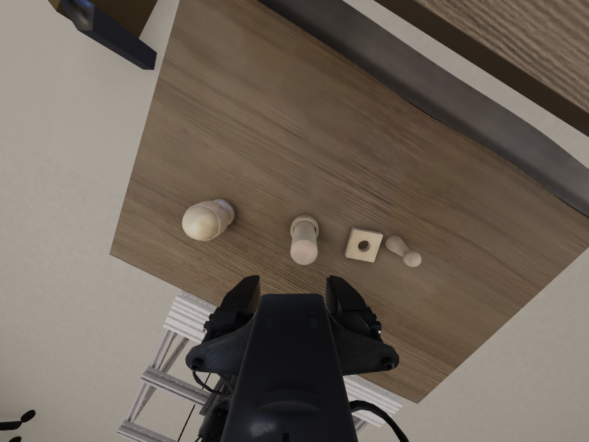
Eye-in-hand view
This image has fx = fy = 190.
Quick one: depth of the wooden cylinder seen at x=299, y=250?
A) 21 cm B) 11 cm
A
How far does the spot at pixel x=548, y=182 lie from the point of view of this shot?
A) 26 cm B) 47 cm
A
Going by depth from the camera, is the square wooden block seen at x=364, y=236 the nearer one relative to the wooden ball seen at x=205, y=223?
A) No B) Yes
A
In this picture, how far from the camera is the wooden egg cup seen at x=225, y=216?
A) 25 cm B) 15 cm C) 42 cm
A
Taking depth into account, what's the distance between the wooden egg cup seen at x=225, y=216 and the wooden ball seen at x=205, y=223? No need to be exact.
3 cm
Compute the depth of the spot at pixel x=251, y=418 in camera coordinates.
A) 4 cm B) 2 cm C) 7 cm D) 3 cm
A
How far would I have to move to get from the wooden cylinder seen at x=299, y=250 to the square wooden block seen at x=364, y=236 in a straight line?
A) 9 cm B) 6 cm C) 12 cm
C
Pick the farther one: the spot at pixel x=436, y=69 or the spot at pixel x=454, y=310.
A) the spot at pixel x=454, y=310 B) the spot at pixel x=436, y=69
A
